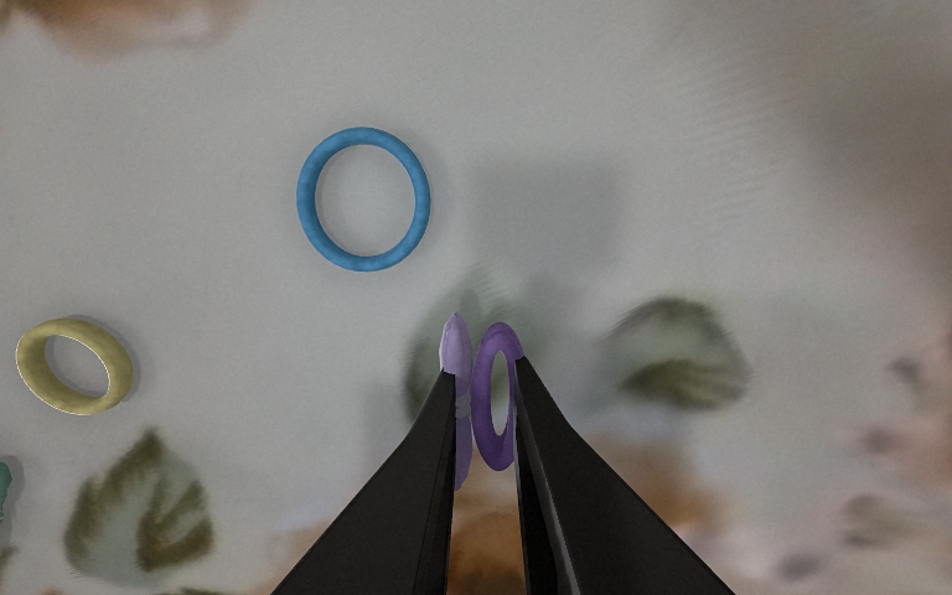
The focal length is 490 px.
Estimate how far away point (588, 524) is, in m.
0.069
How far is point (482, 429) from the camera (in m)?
0.126
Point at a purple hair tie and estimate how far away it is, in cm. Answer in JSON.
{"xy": [489, 444], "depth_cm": 12.7}
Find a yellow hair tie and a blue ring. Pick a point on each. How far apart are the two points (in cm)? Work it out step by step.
Yellow hair tie: pixel (51, 392), depth ≈ 15.4 cm
Blue ring: pixel (322, 238), depth ≈ 14.2 cm
Difference across the image ≈ 10.1 cm
Depth difference = 15.4 − 14.2 = 1.2 cm
Total distance = √(difference across the image² + depth difference²) = √(10.1² + 1.2²) = 10.2 cm
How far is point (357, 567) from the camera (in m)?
0.066
